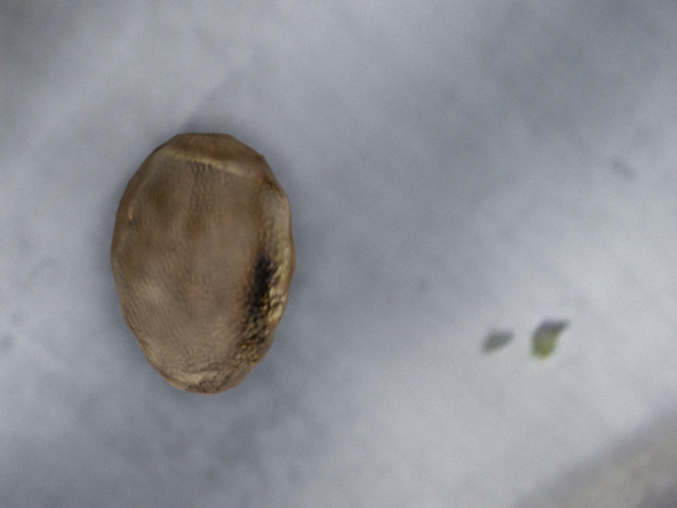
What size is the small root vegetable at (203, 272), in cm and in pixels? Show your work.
Physical size ≈ 5.4 cm
Edges: (203, 133), (203, 394)
Size in the image = 394 − 133 = 261 px
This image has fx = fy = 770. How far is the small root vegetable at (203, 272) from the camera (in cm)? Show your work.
Depth = focal length × physical size ÷ size in the image = 770 × 5.4 ÷ 261 = 15.9 cm
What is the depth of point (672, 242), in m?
0.20
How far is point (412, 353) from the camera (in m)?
0.20
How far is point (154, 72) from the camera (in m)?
0.17
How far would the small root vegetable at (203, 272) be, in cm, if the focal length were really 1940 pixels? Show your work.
Depth = focal length × physical size ÷ size in the image = 1940 × 5.4 ÷ 261 = 40.1 cm
